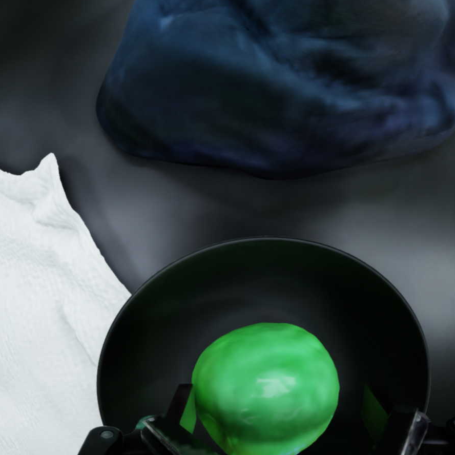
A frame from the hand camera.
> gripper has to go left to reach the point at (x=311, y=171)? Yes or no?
no
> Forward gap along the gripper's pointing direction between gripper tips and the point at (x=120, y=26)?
0.04 metres
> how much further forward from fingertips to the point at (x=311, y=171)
0.01 metres
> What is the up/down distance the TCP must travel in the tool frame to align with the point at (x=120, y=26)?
0.23 metres up
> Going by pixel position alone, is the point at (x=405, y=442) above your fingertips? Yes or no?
no
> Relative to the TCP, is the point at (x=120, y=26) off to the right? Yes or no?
no
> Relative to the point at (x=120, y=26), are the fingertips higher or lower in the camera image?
lower
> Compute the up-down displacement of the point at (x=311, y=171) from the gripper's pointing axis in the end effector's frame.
0.11 metres up
